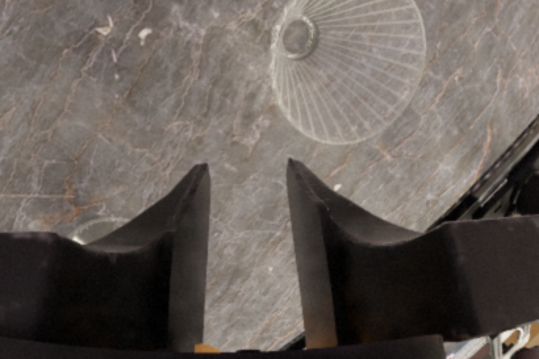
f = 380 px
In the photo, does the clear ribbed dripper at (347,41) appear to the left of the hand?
no
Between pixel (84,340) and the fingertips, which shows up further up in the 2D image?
the fingertips
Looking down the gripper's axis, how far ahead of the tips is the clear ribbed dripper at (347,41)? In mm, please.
about 108 mm
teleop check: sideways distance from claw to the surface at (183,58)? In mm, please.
38 mm to the left
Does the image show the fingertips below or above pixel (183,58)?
below
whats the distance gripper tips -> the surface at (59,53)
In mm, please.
about 145 mm
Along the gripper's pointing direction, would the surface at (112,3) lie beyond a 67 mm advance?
yes
